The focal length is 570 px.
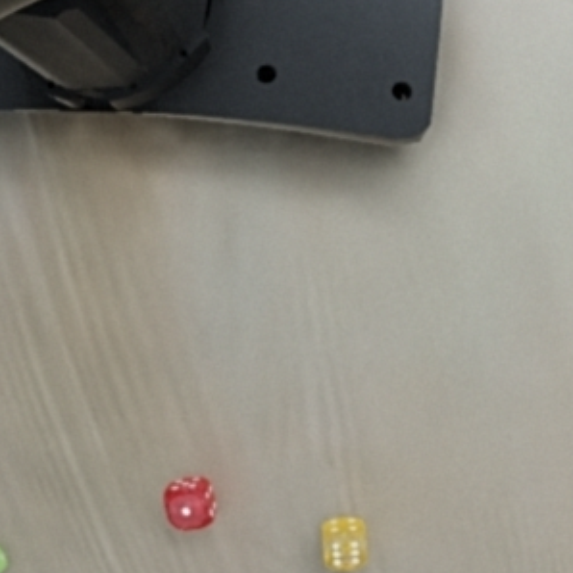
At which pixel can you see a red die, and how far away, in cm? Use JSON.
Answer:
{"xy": [183, 502], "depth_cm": 16.8}

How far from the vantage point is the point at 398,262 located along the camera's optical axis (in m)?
0.177

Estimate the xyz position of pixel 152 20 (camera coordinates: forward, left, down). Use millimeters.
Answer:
(129, 33, -66)

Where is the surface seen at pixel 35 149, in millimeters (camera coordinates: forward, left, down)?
(183, 87, -49)

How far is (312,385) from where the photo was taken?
17.9cm

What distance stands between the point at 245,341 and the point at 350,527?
0.069 m

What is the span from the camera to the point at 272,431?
0.180 meters

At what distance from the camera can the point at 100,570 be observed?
0.184 meters

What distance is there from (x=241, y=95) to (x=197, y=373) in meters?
0.088

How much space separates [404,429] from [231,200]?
9.2cm

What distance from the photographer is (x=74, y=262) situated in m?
0.183

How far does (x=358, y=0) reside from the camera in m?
0.160

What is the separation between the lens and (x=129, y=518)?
0.183m

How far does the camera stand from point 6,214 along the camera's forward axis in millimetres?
184

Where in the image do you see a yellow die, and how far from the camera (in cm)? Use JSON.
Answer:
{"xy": [347, 545], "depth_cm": 16.5}

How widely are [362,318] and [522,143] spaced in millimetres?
79
